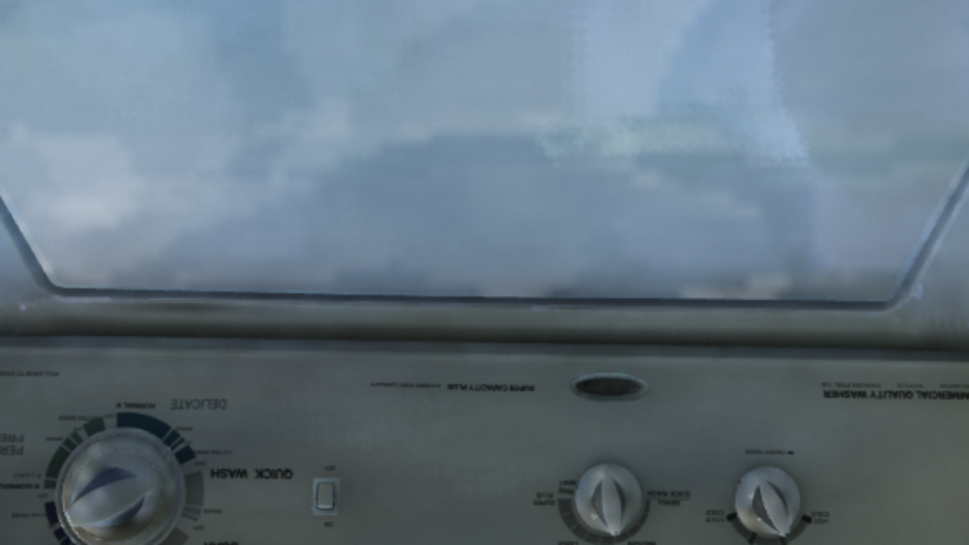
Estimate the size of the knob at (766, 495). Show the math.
Physical size ~ 3.9 cm
Opposite edges: (764, 534), (769, 467)
Size in the image = sqrt((769 - 764)**2 + (534 - 467)**2) = 67 px
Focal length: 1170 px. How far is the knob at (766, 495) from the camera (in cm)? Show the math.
Distance = focal length * physical size / size in the image = 1170 * 3.9 / 67 = 68.1 cm
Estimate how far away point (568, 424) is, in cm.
70.4
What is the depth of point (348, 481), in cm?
69.2
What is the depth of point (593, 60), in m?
0.523
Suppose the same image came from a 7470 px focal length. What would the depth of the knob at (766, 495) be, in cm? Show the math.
Distance = focal length * physical size / size in the image = 7470 * 3.9 / 67 = 434.8 cm
